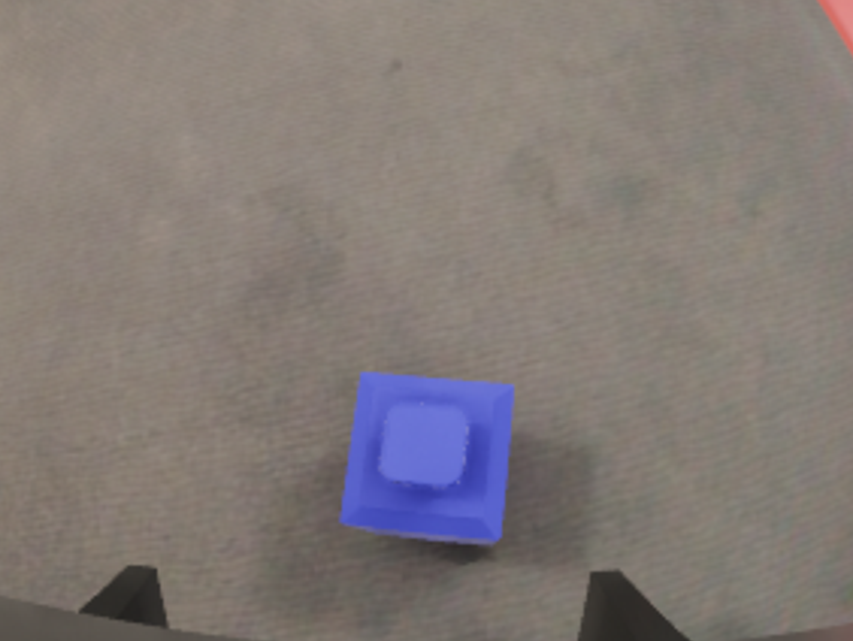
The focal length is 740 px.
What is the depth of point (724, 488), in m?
0.253
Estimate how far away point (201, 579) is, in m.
0.262
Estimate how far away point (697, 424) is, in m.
0.265
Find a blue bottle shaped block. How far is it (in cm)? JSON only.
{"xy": [415, 430], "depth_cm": 18.9}
